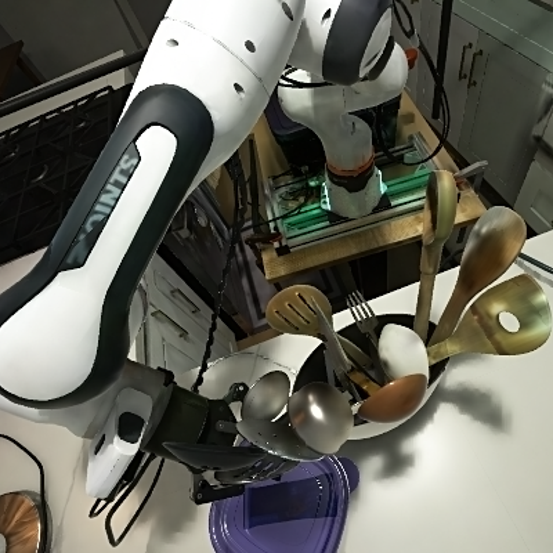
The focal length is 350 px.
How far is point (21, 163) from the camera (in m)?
1.23
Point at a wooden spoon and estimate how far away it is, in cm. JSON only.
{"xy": [494, 255], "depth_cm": 35.5}
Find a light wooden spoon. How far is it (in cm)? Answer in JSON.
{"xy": [513, 297], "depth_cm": 29.9}
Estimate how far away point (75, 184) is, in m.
1.02
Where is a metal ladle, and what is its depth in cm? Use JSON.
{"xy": [333, 425], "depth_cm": 27.7}
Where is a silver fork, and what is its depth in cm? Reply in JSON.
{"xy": [372, 322], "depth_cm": 43.9}
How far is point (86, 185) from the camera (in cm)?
23.4
